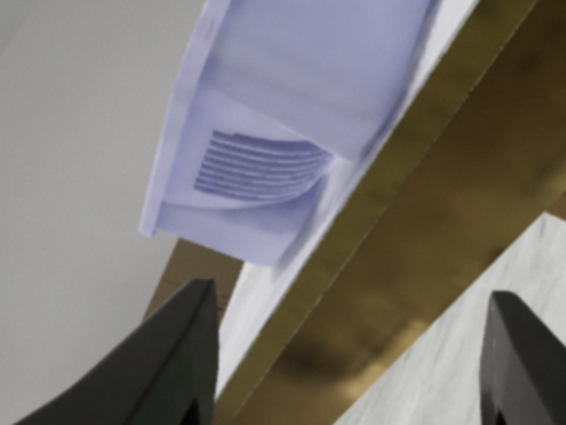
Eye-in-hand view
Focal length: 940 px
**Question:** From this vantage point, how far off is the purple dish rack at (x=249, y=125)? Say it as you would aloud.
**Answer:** four hundred twenty millimetres

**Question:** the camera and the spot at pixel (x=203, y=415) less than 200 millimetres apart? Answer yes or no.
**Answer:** yes

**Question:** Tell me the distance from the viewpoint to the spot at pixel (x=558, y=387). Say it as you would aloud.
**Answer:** eighty-eight millimetres

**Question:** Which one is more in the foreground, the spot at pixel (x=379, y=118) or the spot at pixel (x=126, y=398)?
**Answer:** the spot at pixel (x=126, y=398)

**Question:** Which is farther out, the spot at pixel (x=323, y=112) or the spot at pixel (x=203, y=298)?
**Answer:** the spot at pixel (x=323, y=112)

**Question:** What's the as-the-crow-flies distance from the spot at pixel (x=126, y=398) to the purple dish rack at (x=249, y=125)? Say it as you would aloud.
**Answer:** three hundred forty millimetres

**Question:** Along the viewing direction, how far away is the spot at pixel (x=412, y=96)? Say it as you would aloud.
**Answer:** three hundred fifty-eight millimetres

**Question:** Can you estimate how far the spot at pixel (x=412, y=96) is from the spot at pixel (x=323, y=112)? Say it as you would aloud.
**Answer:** forty-three millimetres

